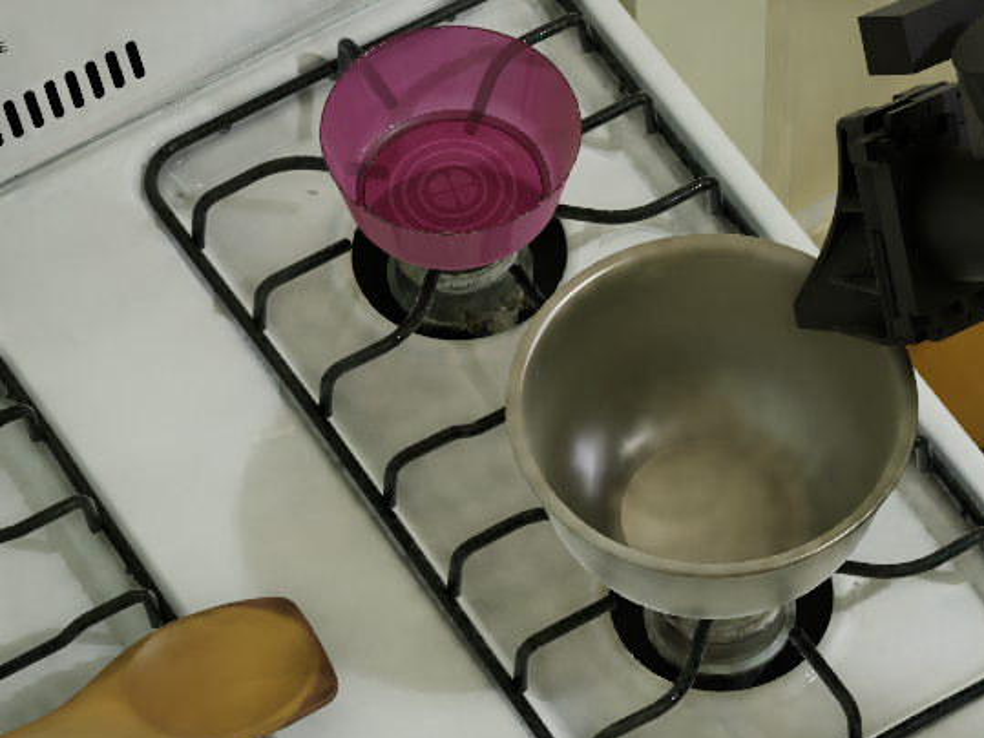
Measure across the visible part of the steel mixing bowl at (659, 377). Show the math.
Physical size ≈ 17.5 cm
Opposite edges: (565, 281), (848, 558)
Apparent size = √((848 - 565)² + (558 - 281)²) = 396 px
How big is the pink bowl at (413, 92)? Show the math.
Physical size ≈ 11.9 cm
Opposite edges: (343, 200), (571, 85)
Apparent size = √((571 - 343)² + (200 - 85)²) = 255 px
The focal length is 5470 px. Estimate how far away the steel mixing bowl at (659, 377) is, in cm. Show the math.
Depth = focal length × physical size / apparent size = 5470 × 17.5 / 396 = 241.7 cm
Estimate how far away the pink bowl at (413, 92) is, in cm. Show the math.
Depth = focal length × physical size / apparent size = 5470 × 11.9 / 255 = 255.3 cm
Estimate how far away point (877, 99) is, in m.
3.45
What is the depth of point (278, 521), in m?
2.48
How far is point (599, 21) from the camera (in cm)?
263.4
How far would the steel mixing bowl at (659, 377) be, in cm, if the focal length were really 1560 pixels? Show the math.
Depth = focal length × physical size / apparent size = 1560 × 17.5 / 396 = 68.9 cm
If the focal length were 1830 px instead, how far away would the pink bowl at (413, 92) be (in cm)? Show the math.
Depth = focal length × physical size / apparent size = 1830 × 11.9 / 255 = 85.4 cm
